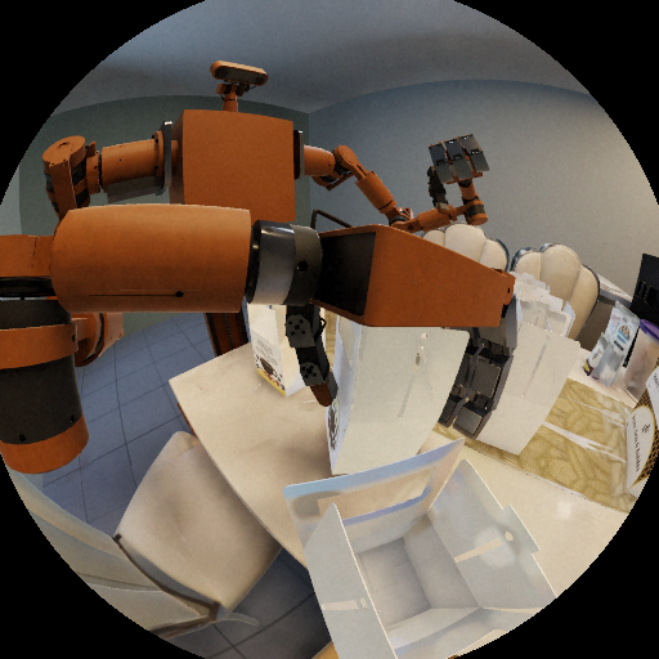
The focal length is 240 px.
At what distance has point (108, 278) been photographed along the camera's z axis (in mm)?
63

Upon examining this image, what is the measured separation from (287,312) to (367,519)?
175mm

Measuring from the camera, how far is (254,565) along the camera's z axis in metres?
0.31

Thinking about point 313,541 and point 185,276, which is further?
point 313,541

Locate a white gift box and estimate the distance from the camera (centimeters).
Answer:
(402,550), 18.1 centimeters

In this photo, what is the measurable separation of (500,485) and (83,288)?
1.449 feet

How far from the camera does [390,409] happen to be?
0.697ft

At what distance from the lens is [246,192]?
47.6cm

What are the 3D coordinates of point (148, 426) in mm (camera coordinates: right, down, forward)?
(-1095, 588, 1100)

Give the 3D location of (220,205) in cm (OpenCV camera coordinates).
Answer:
(-23.7, -27.1, 44.4)

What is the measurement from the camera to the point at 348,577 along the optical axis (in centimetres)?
6.2

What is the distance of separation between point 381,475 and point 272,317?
0.34 m

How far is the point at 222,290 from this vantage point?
0.291 feet

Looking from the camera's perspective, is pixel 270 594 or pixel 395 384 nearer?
pixel 395 384

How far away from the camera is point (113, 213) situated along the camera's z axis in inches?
2.40

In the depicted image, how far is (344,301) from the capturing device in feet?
0.30

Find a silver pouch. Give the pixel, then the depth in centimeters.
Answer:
[600,367], 36.2 centimeters

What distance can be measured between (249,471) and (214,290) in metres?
0.30

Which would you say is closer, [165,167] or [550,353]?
[550,353]
